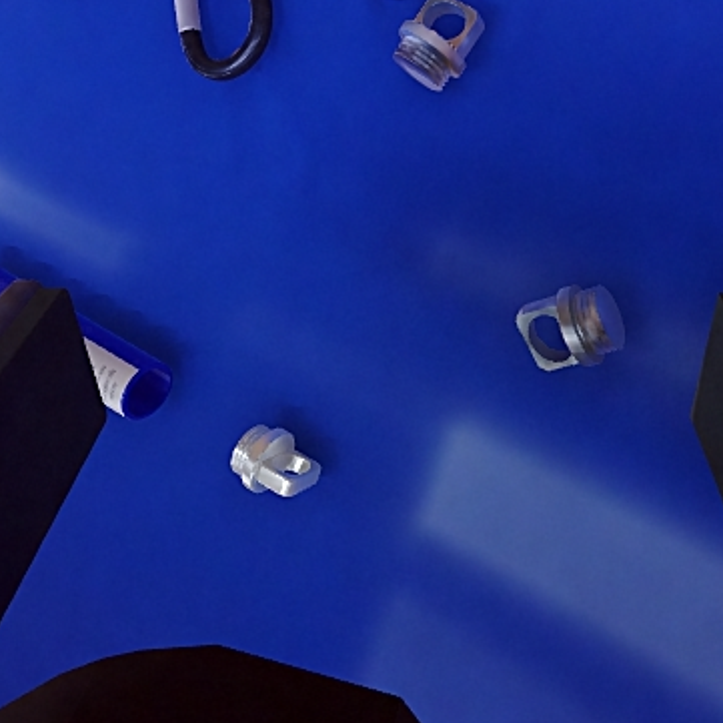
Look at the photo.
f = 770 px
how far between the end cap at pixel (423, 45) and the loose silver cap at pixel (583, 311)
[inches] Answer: ~1.9 inches
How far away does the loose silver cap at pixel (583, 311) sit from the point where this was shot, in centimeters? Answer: The camera is 11.2 centimeters from the loose silver cap at pixel (583, 311).
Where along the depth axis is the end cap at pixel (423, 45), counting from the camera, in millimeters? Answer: It's roughly 118 millimeters from the lens.
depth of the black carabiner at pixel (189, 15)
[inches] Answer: Roughly 5.9 inches from the viewpoint.
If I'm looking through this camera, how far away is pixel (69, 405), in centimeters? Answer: Roughly 9.9 centimeters.
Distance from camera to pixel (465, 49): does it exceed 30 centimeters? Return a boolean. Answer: false
